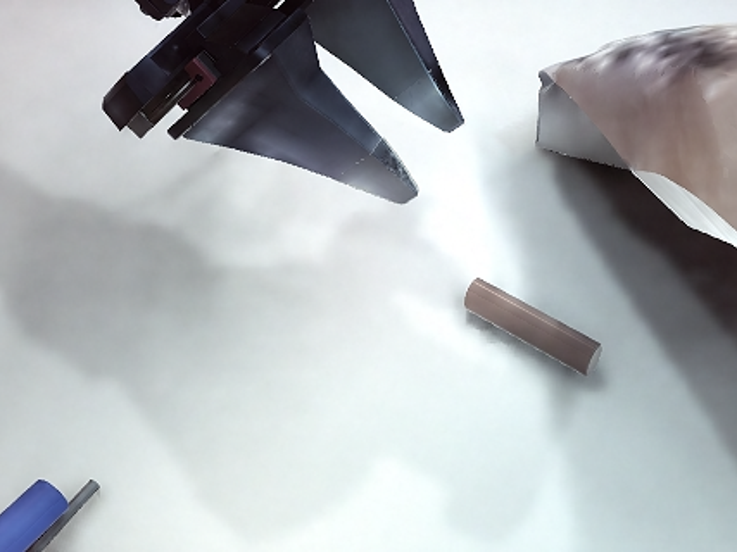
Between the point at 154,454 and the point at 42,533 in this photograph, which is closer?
the point at 42,533

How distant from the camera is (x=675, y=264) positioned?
0.430 m

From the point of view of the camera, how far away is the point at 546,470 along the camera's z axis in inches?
14.08

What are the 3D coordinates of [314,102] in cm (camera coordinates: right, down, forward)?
(-1.7, -5.7, 32.6)

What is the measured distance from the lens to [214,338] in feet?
1.319

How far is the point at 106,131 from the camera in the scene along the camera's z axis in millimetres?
497

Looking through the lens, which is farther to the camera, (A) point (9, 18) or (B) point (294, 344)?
(A) point (9, 18)

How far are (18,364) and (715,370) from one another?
273 mm

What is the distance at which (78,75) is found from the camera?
1.743 ft

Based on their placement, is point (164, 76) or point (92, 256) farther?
point (92, 256)

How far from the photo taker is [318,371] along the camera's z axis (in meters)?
0.390

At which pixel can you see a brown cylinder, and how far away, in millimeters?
(506, 318), 393 millimeters

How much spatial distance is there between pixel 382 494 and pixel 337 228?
0.455ft

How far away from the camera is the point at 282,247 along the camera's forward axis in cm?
43.9

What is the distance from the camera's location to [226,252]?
437mm

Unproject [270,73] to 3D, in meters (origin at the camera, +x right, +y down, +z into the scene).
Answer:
(-0.030, -0.063, 0.310)

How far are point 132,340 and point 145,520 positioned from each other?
0.083 m

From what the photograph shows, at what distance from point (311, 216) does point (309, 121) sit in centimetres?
12.4
